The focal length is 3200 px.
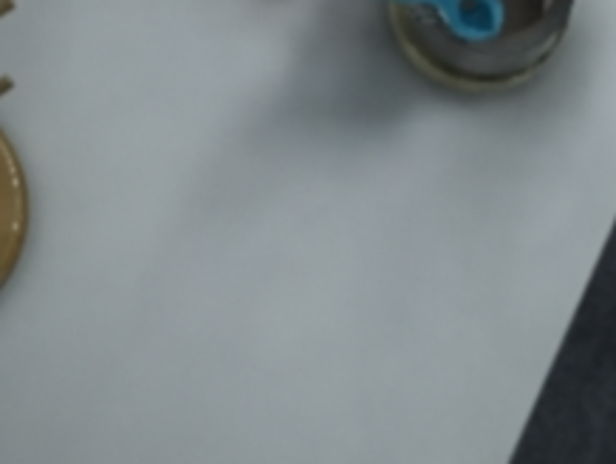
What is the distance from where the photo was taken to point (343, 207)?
2.043m

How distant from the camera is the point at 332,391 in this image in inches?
79.47

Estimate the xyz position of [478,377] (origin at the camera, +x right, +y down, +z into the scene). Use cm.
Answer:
(10.8, 9.2, 202.8)

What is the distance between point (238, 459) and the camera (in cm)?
200.5

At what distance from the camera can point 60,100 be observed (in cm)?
204.1

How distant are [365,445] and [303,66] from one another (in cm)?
24.7

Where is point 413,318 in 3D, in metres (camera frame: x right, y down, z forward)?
(0.067, 0.055, 2.032)

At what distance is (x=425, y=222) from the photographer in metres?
2.046

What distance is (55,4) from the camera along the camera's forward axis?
205.3 cm

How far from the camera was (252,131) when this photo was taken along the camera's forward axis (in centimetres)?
204.8

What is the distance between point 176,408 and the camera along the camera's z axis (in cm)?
200.8

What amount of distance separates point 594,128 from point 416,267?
14.9 cm

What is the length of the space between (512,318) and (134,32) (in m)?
0.303
